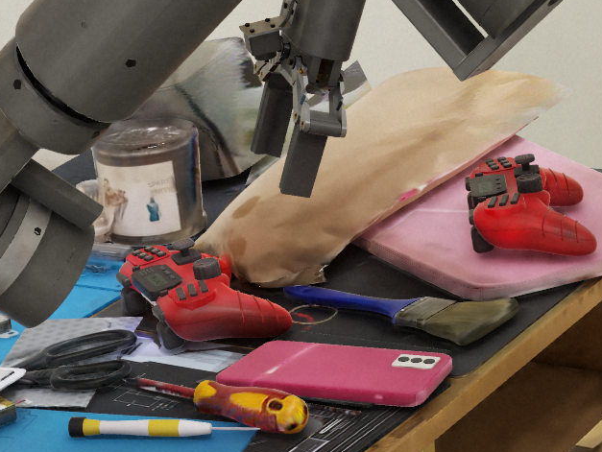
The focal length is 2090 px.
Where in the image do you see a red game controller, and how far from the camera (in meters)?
(203, 306), 1.623 meters

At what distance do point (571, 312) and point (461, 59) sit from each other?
793 millimetres

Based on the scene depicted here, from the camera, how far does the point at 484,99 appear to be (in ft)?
6.741

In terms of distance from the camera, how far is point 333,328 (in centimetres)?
166.6

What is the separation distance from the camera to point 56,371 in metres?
1.591

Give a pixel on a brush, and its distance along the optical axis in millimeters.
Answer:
[469,315], 1623 millimeters

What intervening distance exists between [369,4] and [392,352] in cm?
123.6

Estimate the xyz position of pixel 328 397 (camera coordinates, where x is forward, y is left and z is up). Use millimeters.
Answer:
(1523, -20, -125)

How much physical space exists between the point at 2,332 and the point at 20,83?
0.732 m

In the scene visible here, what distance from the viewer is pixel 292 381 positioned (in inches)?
60.47

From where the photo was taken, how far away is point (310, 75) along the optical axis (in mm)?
1548

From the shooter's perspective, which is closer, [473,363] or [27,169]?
[27,169]

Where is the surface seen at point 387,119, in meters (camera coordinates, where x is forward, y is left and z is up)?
(1.974, -0.081, 0.100)

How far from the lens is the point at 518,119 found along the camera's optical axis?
2046 mm

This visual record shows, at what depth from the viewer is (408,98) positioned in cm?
204.3

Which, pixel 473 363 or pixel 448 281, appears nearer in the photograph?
pixel 473 363

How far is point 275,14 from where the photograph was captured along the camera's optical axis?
8.385 feet

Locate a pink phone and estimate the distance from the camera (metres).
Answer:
[387, 385], 1.516 metres

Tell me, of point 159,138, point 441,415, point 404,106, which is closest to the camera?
point 441,415

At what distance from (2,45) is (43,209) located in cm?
109.1
